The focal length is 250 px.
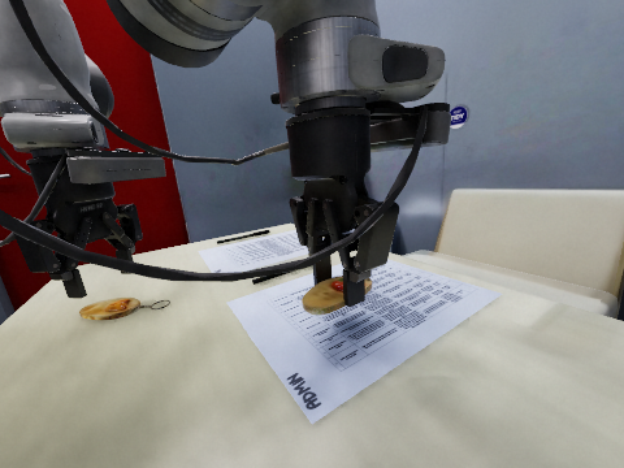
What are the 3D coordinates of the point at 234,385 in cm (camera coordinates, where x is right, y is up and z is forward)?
(-6.6, -12.8, 21.2)

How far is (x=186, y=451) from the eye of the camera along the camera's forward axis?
6.39 inches

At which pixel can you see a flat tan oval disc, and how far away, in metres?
(330, 289), 0.273 metres

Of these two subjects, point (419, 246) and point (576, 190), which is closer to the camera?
point (576, 190)

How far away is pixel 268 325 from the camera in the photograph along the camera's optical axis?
29.0 centimetres

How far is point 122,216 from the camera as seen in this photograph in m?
0.375

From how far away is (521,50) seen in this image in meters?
1.171

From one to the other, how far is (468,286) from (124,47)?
1.893 metres

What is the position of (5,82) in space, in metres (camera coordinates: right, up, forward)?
(-0.313, 0.155, 0.245)

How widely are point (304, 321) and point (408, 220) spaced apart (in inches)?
68.32

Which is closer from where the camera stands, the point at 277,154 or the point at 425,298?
the point at 425,298

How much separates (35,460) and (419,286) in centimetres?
39.0

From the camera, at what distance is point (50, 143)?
0.239 m

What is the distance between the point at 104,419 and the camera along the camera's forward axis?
18.8cm

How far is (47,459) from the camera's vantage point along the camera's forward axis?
161 mm

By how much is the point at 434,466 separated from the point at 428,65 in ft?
0.827

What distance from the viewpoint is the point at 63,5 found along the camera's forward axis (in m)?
0.268

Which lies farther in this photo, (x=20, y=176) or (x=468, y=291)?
(x=20, y=176)
